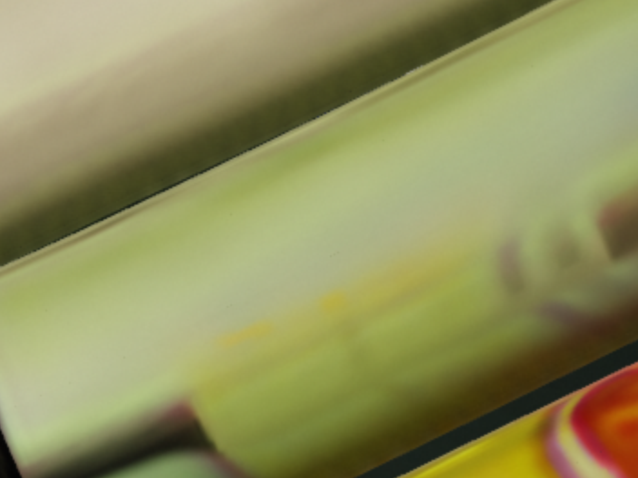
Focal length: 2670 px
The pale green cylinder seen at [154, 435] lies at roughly 36.7 centimetres from the camera.
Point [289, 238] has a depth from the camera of 37.2 centimetres.
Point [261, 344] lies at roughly 36.8 centimetres from the camera.
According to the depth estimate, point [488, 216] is 37.0 centimetres from the camera.
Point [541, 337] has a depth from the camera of 37.7 centimetres.
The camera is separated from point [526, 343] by 37.6 centimetres.
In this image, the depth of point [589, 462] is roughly 35.8 centimetres.
